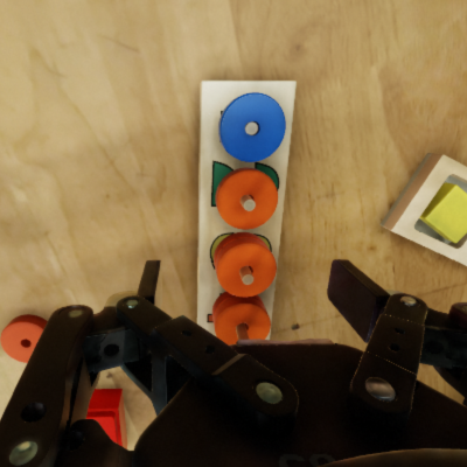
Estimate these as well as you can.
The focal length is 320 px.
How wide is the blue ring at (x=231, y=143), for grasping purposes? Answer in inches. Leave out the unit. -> 1.4
